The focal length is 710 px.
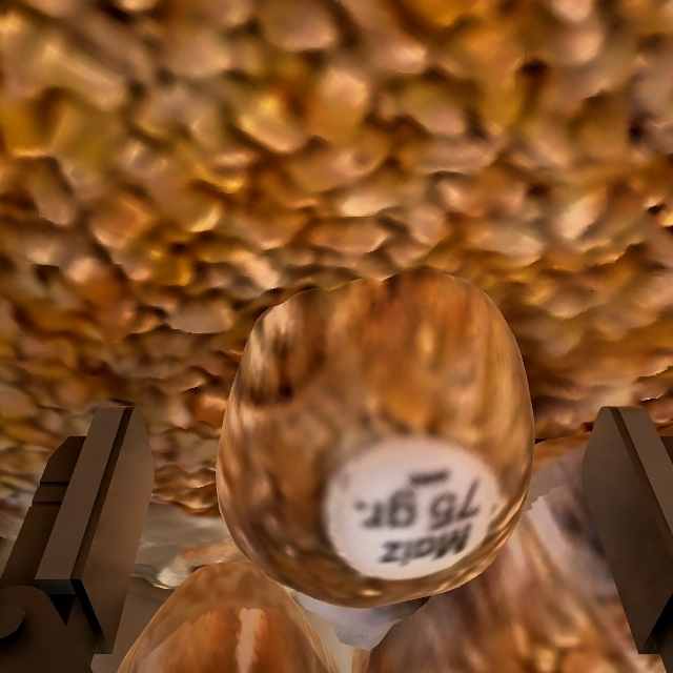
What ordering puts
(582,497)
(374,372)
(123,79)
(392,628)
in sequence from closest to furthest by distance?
(123,79) < (374,372) < (582,497) < (392,628)

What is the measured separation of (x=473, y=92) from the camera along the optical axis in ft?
0.30

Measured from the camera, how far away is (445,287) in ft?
0.40

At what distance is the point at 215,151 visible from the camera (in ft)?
0.33

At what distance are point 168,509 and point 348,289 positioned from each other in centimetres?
10.2

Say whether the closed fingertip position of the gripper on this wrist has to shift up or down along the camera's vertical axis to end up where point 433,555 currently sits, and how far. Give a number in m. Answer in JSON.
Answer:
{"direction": "down", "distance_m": 0.022}

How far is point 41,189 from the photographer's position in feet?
0.35

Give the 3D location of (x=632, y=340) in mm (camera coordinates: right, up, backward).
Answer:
(57, -1, -137)

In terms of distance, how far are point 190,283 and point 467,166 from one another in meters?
0.05

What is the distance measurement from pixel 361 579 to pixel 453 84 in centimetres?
8.2

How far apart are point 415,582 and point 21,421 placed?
0.10 meters

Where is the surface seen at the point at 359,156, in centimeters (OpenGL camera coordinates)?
(0.3, 2.5, -9.9)

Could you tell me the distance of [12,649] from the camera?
0.09 metres

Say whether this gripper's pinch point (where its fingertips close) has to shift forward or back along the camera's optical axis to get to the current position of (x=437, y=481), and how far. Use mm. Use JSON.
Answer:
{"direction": "back", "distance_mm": 27}

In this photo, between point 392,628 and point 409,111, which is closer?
point 409,111

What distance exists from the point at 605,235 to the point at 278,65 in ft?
0.19

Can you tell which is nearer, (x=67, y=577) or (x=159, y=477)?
(x=67, y=577)

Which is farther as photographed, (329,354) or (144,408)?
(144,408)

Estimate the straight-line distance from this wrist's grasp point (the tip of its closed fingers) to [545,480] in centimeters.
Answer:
4.4

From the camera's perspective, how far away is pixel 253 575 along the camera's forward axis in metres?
0.14

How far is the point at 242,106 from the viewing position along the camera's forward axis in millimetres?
94

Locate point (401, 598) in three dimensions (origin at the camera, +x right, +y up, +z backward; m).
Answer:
(0.012, -0.049, -0.134)

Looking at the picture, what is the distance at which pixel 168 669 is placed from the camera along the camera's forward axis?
126 mm

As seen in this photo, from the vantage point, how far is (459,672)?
5.90 inches

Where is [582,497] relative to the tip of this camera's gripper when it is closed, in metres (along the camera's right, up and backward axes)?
(0.044, -0.018, -0.006)

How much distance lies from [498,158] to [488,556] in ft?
0.25

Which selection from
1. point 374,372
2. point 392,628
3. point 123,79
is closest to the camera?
point 123,79
